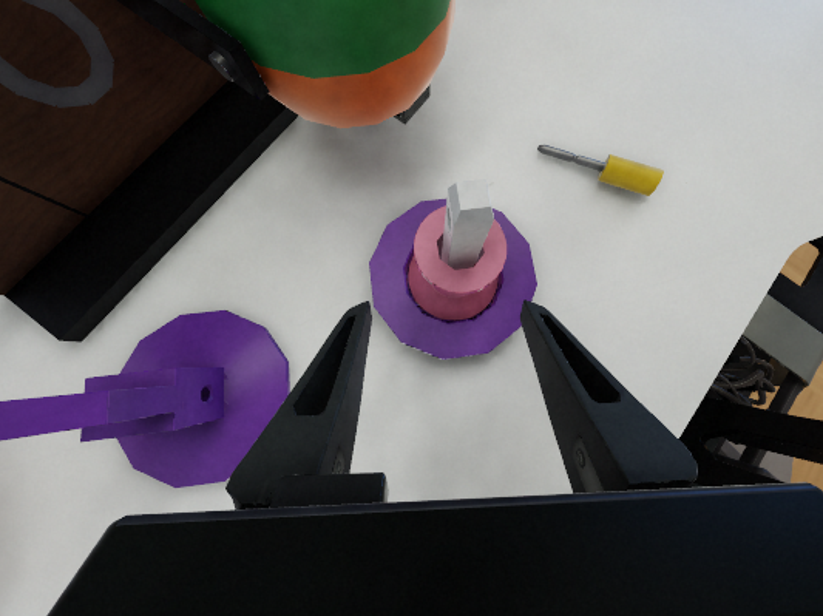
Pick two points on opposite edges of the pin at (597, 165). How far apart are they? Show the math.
Physical size ~ 8.3 cm
Endpoints: (537, 147), (658, 183)
Apparent size = sqrt((658 - 537)**2 + (183 - 147)**2) = 126 px
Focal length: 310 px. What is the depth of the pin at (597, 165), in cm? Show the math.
Depth = focal length * physical size / apparent size = 310 * 8.3 / 126 = 20.4 cm
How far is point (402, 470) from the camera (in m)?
0.186
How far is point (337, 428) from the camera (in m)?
0.073
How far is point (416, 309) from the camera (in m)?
0.185
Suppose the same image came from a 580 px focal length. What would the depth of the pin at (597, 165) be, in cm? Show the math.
Depth = focal length * physical size / apparent size = 580 * 8.3 / 126 = 38.2 cm
